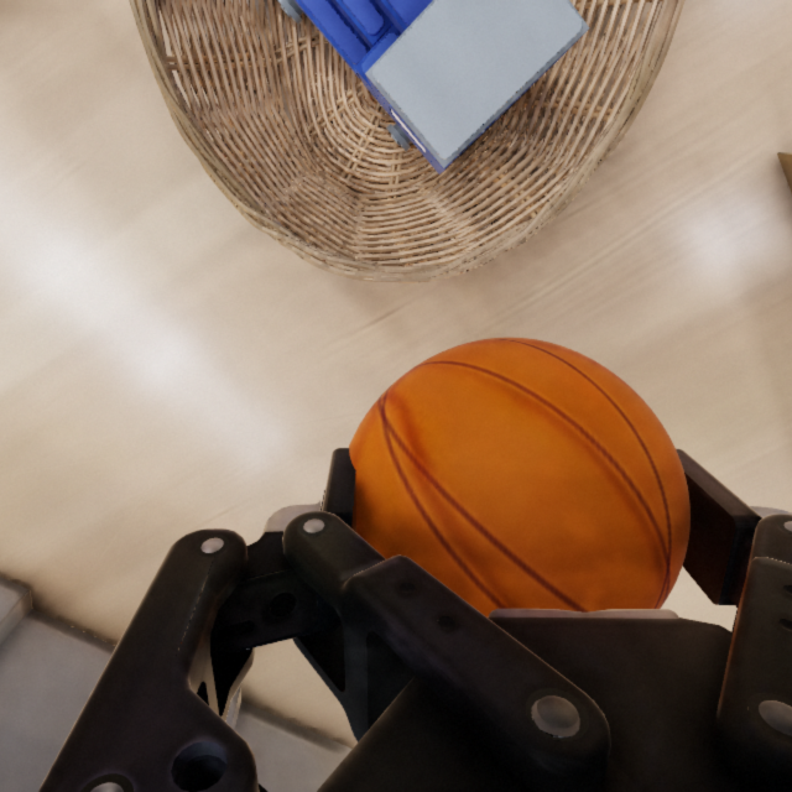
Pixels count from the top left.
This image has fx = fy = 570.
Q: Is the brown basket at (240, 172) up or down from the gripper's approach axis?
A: Up
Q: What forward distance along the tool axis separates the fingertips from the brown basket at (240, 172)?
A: Approximately 40 mm
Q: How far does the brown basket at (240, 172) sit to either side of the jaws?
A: 78 mm to the left
